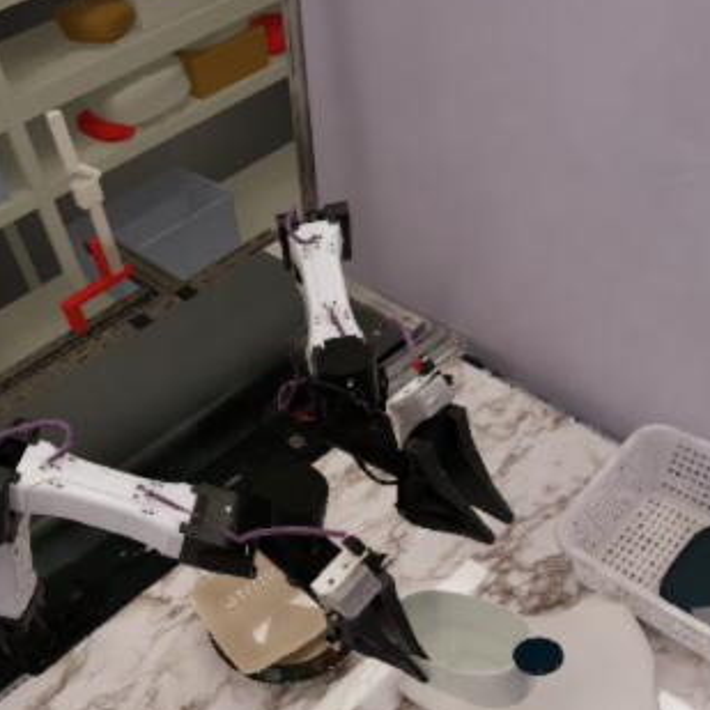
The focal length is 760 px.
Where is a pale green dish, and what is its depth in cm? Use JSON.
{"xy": [469, 635], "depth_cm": 78.2}
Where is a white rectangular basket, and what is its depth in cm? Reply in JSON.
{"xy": [656, 444], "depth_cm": 106.7}
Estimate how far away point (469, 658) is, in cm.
78.3
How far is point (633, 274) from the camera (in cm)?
104.7
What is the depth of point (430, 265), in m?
1.363
